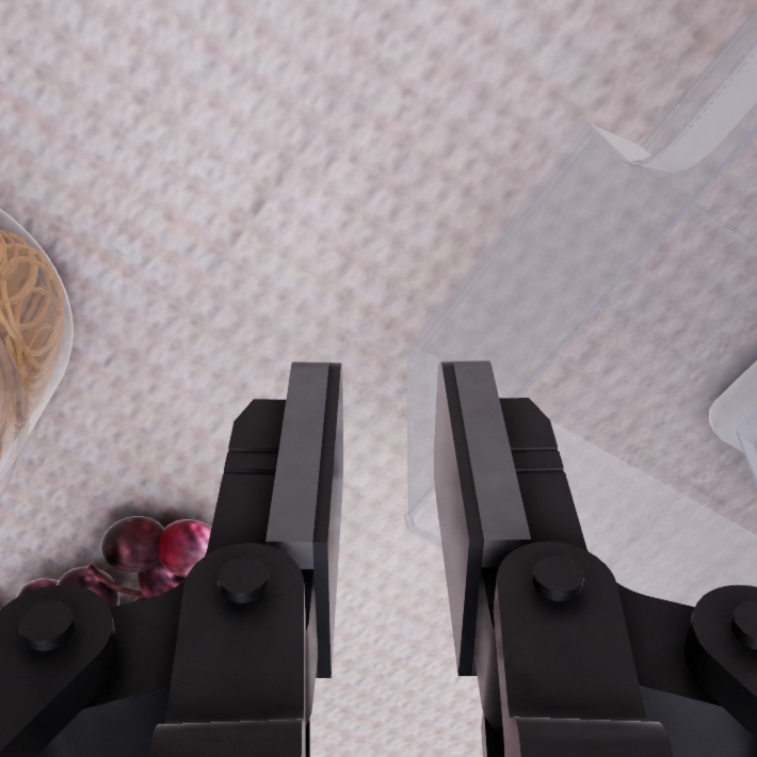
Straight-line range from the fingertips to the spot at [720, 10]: seven inches.
